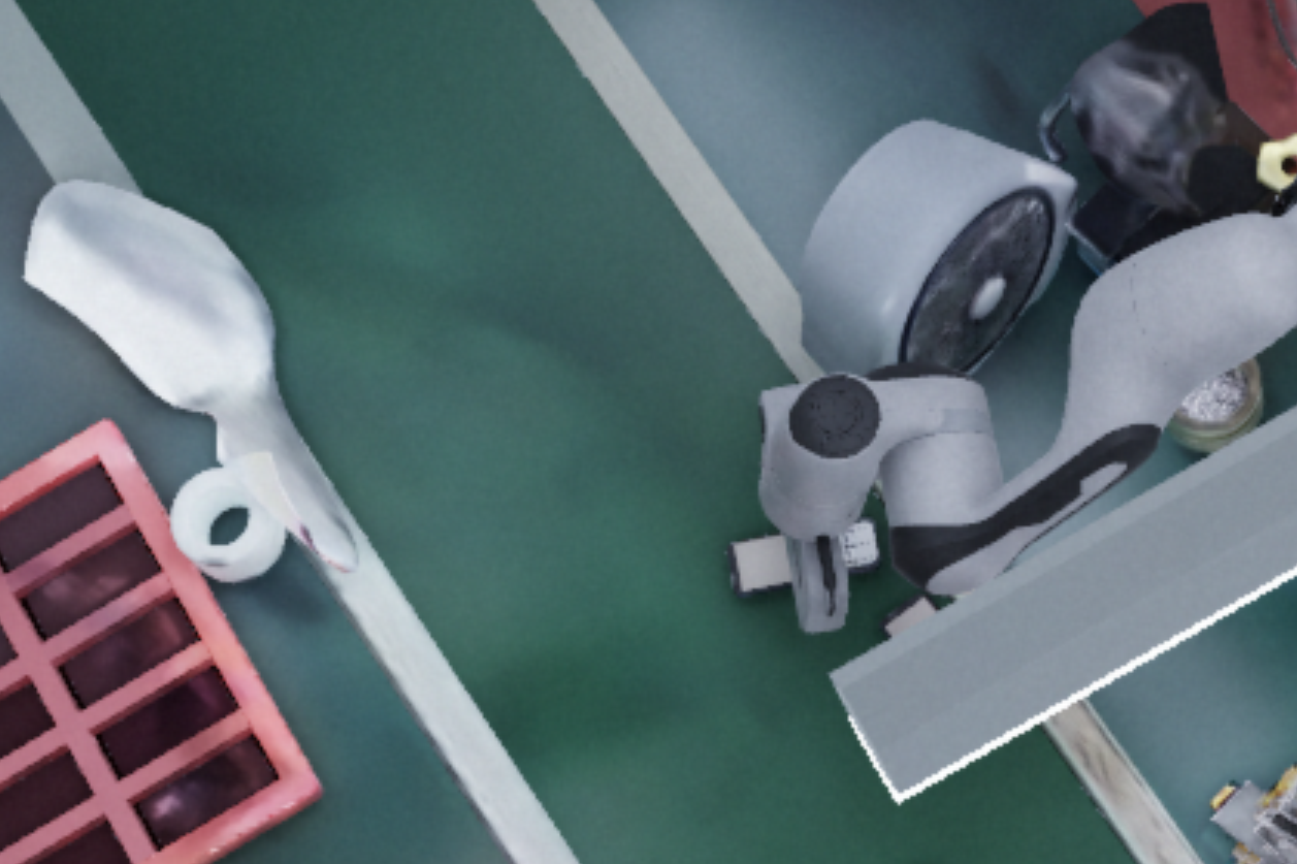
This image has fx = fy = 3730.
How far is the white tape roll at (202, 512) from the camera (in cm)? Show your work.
Real span: about 10.2 cm
Edge pixels: (184, 486), (265, 572)
Span in pixels = sqrt((265 - 184)^2 + (572 - 486)^2) = 118 px
Distance from the camera = focal length * real span / span in pixels = 3730 * 10.2 / 118 = 322.4 cm
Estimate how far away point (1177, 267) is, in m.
2.756
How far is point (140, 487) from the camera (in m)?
3.285
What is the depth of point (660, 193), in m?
3.327
